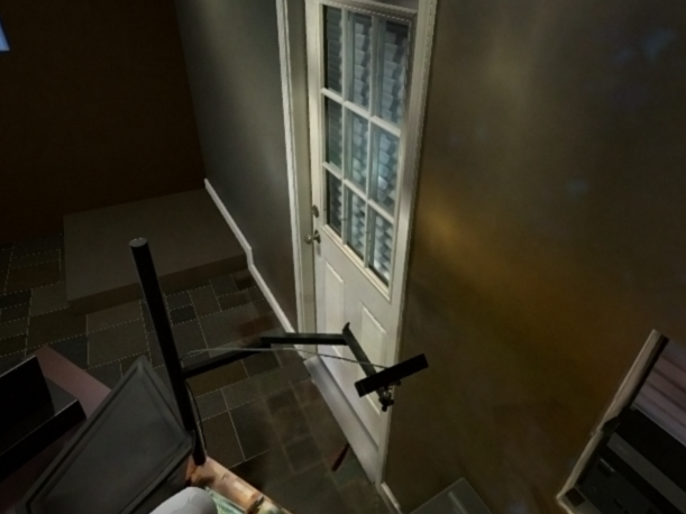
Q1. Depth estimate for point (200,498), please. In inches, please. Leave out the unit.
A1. 33.4

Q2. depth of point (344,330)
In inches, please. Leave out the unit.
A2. 45.8

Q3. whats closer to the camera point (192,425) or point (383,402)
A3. point (383,402)

